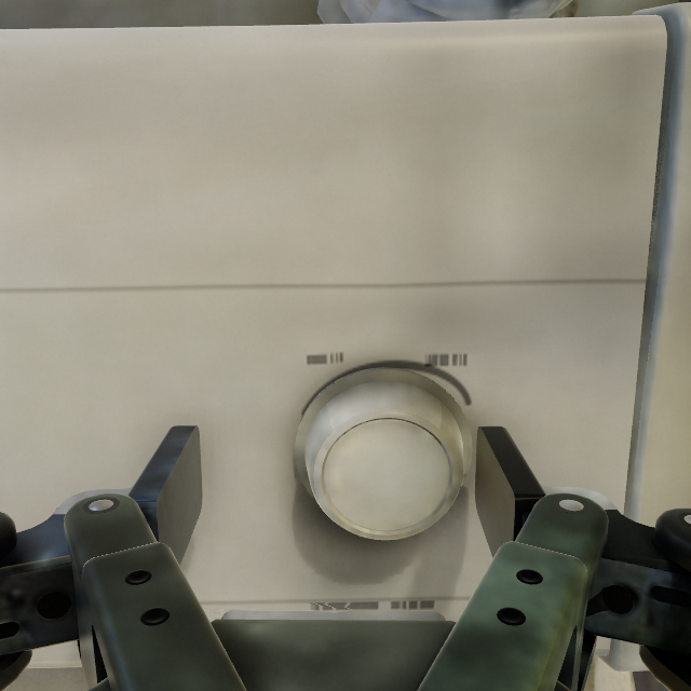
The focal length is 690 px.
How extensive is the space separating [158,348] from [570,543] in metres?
0.11

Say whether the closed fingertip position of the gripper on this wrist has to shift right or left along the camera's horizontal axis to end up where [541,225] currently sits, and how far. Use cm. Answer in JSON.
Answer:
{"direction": "right", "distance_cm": 4.8}

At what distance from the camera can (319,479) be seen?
16.0 cm

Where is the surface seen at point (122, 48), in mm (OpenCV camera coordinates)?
(-49, -65, 152)

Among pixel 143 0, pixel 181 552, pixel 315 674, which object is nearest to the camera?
pixel 315 674

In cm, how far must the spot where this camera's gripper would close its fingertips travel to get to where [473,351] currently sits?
4.1

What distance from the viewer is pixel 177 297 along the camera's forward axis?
16.6cm

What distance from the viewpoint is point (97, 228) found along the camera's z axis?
0.16 metres

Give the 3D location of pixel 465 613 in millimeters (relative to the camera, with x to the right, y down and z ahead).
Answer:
(14, 32, 83)

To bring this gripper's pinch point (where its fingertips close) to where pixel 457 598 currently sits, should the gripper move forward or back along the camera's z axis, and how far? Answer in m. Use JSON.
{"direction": "forward", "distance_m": 0.021}

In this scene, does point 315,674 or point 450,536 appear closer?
point 315,674

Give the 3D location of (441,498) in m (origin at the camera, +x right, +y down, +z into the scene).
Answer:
(0.022, 0.036, 0.162)

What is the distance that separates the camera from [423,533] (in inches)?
7.23

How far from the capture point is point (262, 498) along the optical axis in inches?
7.11

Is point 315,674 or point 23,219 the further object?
point 23,219

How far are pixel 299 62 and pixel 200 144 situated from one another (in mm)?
29

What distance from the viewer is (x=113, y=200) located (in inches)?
6.31

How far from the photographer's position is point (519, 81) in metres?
0.15

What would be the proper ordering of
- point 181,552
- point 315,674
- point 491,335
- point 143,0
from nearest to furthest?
point 315,674 → point 181,552 → point 491,335 → point 143,0

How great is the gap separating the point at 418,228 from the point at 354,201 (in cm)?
1.6

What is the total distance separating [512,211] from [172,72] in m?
0.08

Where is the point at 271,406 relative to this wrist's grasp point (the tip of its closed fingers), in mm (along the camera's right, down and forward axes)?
(-17, -11, 6)

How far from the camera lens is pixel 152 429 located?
17.5cm

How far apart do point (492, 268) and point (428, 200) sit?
0.074ft

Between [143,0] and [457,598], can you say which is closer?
[457,598]

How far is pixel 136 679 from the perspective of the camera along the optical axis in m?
0.07

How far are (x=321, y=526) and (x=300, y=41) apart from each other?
11.9cm
